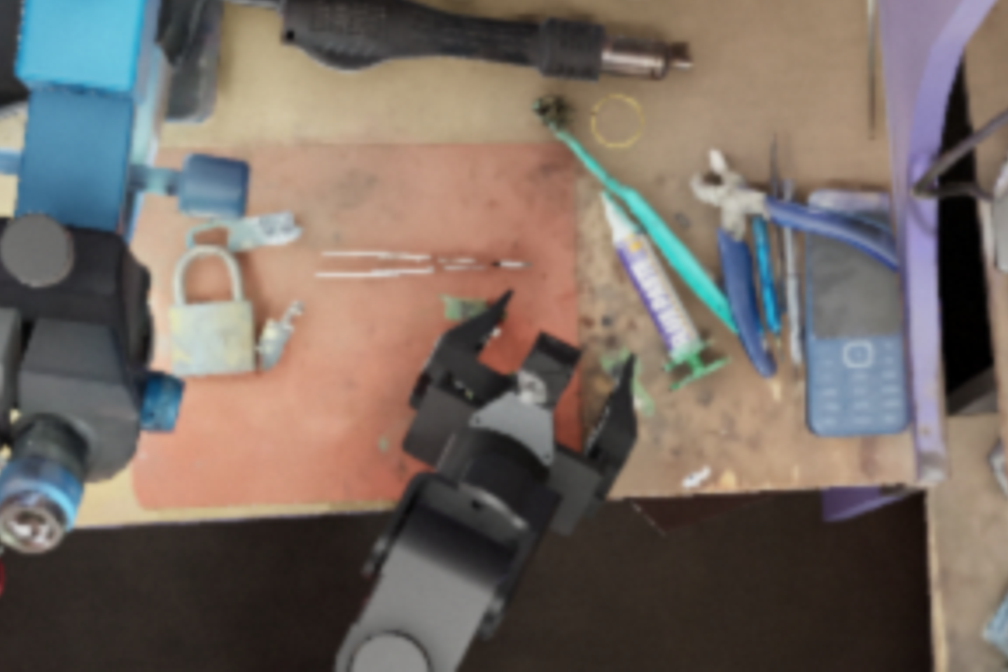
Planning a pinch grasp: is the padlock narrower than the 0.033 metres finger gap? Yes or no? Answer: No
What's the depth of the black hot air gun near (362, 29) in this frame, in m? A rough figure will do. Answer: Roughly 2.6 metres
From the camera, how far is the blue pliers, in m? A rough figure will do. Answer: Roughly 2.6 metres
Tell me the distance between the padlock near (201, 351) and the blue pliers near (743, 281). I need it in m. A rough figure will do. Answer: Roughly 0.3 metres
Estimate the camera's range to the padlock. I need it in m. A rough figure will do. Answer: Roughly 2.6 metres
